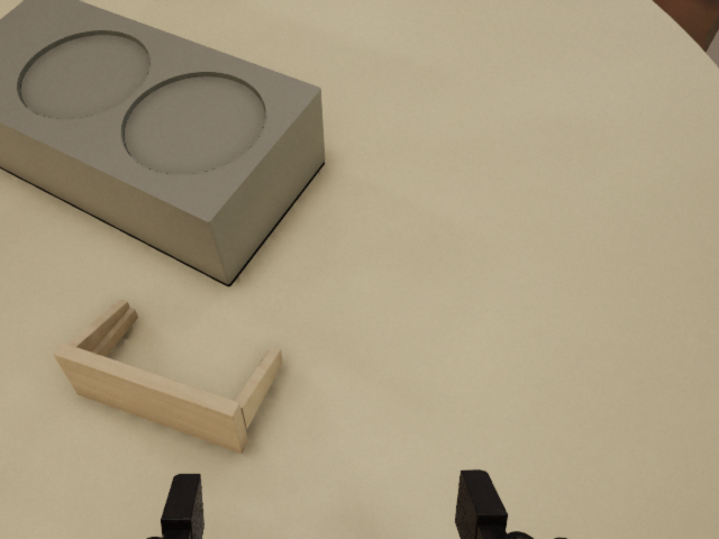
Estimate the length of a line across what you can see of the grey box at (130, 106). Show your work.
Actual size ≈ 13.5 cm
Edges: (78, 208), (169, 33)
Size in the image = √((169 - 78)² + (208 - 33)²) = 197 px
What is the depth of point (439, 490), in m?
0.312
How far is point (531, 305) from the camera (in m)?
0.366
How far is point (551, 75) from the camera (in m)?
0.473
